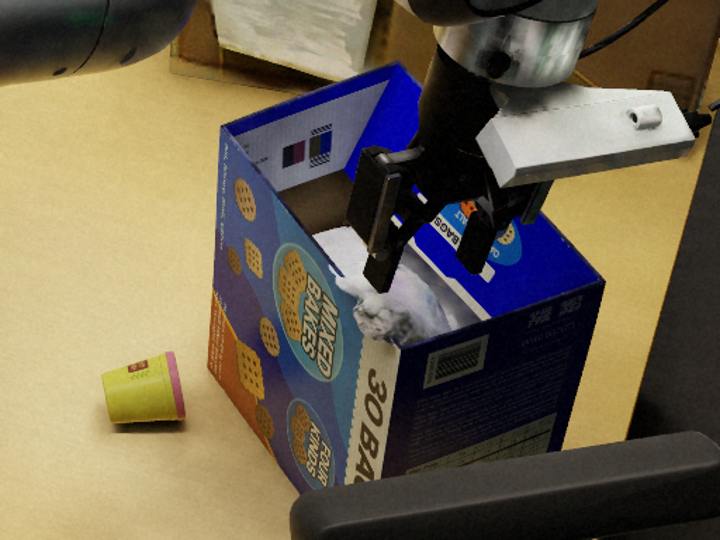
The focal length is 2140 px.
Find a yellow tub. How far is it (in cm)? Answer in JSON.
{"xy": [139, 394], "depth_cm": 156.3}
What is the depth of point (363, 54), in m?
1.845
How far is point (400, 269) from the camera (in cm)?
143.3
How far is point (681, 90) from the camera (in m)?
1.832
